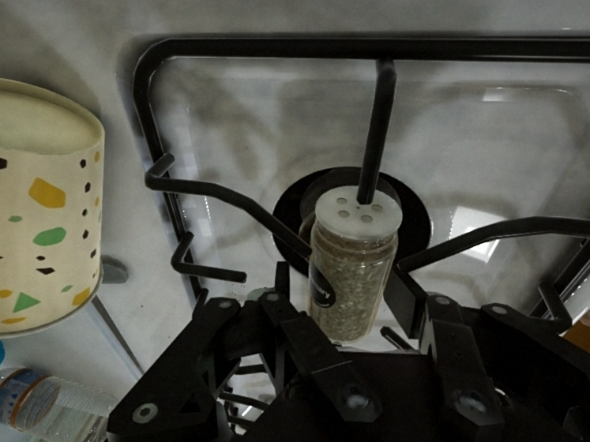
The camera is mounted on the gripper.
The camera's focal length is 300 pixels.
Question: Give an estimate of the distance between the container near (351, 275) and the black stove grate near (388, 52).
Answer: Roughly 92 mm

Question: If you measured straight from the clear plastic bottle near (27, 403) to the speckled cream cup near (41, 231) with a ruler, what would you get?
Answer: Roughly 384 mm

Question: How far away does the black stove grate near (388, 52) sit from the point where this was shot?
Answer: Roughly 113 mm

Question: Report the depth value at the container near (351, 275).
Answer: Roughly 137 mm

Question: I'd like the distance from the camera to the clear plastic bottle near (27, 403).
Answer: Roughly 349 mm

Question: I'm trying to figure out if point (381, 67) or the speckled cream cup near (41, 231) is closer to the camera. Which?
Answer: Point (381, 67)

